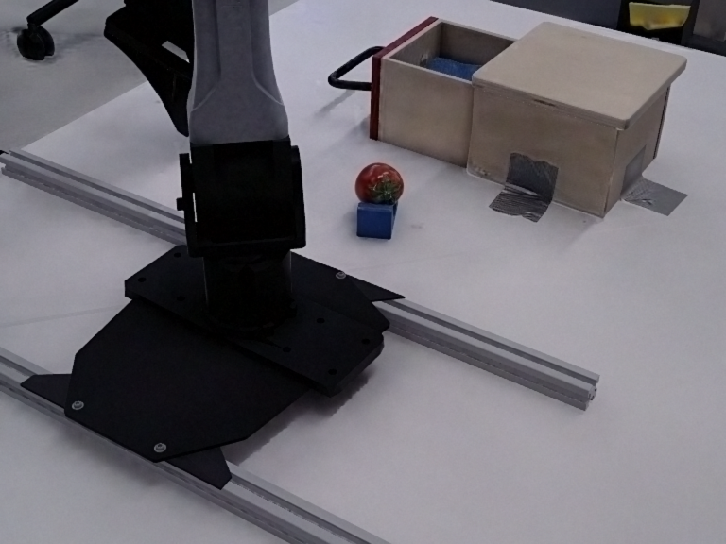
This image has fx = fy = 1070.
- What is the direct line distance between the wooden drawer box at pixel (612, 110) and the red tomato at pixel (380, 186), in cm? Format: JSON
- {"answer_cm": 20.3}
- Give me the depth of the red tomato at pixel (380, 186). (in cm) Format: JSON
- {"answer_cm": 90.4}
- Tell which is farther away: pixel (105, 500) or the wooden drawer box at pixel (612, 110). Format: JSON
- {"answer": "wooden drawer box at pixel (612, 110)"}
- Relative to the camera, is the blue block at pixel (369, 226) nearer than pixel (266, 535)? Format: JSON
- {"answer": false}
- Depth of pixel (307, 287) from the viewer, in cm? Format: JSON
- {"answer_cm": 82.1}
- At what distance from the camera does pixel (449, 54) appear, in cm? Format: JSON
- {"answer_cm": 109.1}
